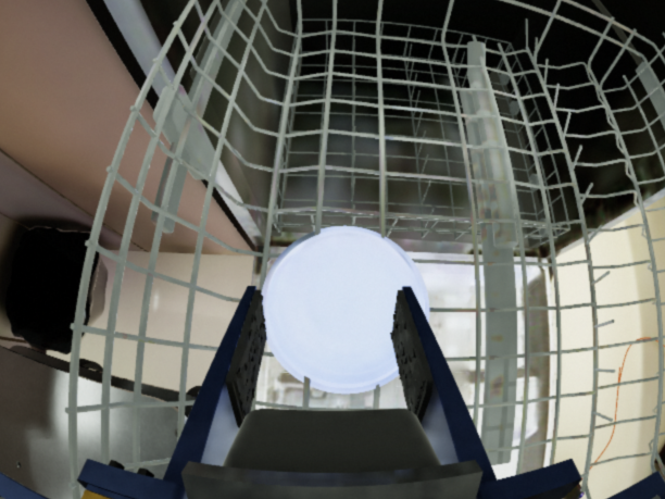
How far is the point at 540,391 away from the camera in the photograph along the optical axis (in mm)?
504

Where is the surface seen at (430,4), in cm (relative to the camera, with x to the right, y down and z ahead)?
(21.8, -53.8, 58.4)

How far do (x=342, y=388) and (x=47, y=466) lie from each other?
0.497m

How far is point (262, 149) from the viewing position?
20.15 inches

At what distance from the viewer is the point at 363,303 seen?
0.643 feet

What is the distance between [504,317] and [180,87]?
0.300 meters

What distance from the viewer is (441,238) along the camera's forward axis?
2.035ft

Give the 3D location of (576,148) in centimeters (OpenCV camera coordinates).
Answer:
(43.3, -17.9, 47.0)

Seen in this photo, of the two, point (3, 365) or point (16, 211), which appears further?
point (16, 211)

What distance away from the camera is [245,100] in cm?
39.1

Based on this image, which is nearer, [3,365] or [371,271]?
[371,271]

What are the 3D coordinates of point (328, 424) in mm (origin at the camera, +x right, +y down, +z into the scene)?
(0, 21, 37)

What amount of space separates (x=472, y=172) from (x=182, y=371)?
667 millimetres

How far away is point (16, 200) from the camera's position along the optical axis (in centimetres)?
45.7

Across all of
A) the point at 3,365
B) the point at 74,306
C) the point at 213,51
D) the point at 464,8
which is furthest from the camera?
the point at 74,306

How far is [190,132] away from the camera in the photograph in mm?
206

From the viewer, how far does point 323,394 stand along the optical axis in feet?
1.698

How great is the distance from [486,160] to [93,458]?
589 mm

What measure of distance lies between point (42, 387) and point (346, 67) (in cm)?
90.2

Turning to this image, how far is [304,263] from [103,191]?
0.120 metres

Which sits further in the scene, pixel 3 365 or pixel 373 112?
pixel 373 112

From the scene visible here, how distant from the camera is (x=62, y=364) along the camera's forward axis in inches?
16.63

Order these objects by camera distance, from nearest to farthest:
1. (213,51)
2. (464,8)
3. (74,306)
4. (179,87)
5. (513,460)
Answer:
(179,87)
(213,51)
(513,460)
(464,8)
(74,306)
